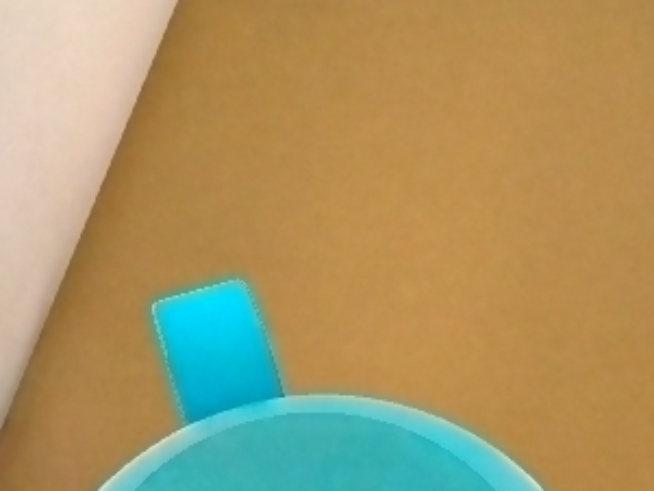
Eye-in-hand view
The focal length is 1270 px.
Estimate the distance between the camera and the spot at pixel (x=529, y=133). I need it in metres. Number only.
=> 0.282
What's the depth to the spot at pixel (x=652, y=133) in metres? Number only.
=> 0.282
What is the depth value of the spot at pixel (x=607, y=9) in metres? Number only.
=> 0.305
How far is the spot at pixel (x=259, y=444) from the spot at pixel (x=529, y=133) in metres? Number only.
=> 0.192
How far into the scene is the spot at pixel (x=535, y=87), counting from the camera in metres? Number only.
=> 0.290
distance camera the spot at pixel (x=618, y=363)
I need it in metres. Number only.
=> 0.248
